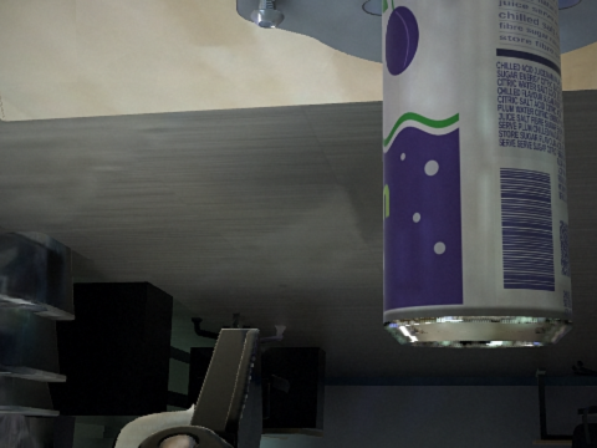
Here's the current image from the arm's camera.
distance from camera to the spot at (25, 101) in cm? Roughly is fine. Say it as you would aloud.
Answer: fifty centimetres
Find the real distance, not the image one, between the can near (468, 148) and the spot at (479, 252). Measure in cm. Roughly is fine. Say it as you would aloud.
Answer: three centimetres
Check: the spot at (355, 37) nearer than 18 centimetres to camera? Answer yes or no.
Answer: no
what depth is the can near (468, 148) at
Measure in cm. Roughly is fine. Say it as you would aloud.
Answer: twenty-two centimetres
